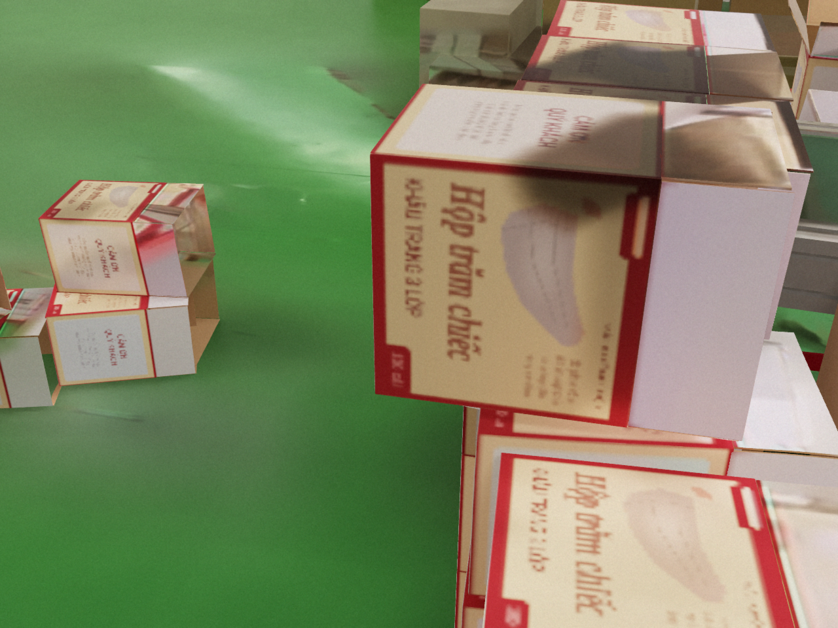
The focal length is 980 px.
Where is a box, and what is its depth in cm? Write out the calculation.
Location: (548, 255)
Opposite edges: (371, 228), (776, 277)
Size in the image = sqrt((776 - 371)^2 + (277 - 228)^2) = 408 px
Real size: about 28.8 cm
Depth = focal length * real size / size in the image = 980 * 28.8 / 408 = 69.2 cm
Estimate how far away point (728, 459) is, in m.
0.767
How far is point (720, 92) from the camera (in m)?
1.035
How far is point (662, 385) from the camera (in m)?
0.732
